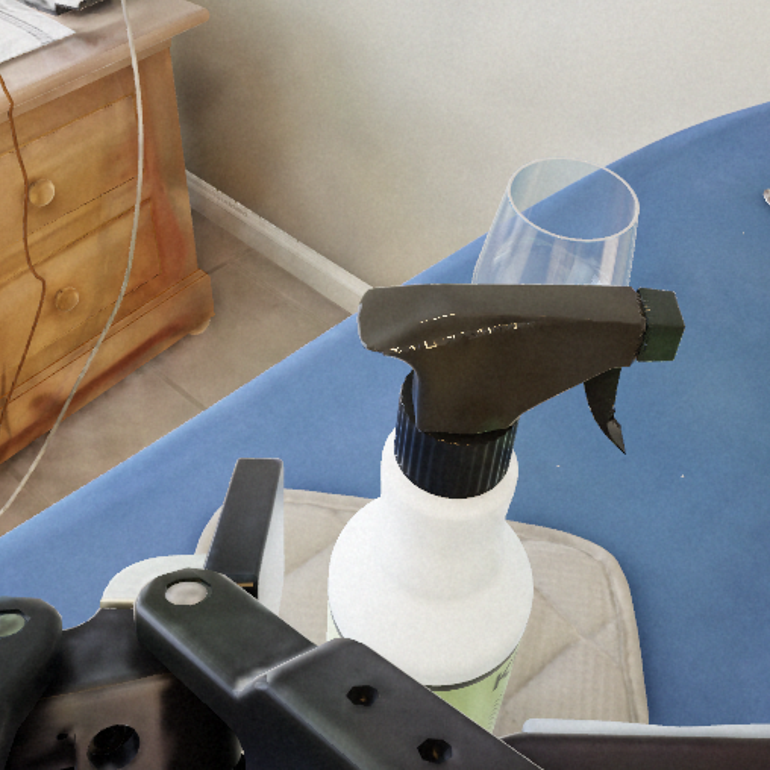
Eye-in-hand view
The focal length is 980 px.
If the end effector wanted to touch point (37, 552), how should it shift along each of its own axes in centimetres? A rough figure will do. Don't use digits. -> left: nineteen centimetres, down: sixteen centimetres, forward: twenty-seven centimetres
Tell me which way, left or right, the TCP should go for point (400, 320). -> left
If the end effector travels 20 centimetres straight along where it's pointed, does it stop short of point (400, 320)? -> nope
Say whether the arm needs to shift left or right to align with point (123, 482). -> left
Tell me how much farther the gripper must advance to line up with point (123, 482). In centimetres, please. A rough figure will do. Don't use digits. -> thirty-one centimetres
